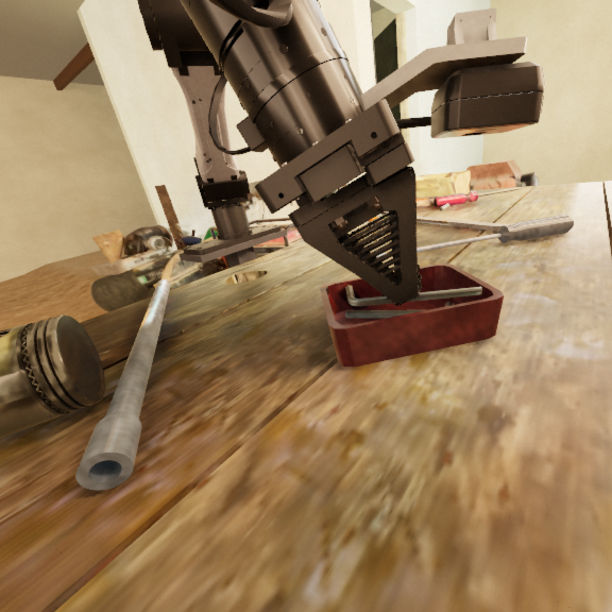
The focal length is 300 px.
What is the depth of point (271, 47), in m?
0.128
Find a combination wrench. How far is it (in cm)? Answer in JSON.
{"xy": [447, 221], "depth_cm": 50.8}
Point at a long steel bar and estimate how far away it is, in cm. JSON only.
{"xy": [118, 439], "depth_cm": 13.1}
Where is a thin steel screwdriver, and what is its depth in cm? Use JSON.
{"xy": [548, 230], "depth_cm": 36.8}
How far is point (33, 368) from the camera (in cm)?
15.1
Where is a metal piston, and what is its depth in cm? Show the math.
Location: (38, 370)
Opposite edges: (7, 329), (32, 425)
Apparent span = √((32 - 7)² + (425 - 329)²) = 99 px
Real span ≈ 5.4 cm
Depth = focal length · real span / apparent span = 300 · 5.4 / 99 = 16.4 cm
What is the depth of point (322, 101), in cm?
13.6
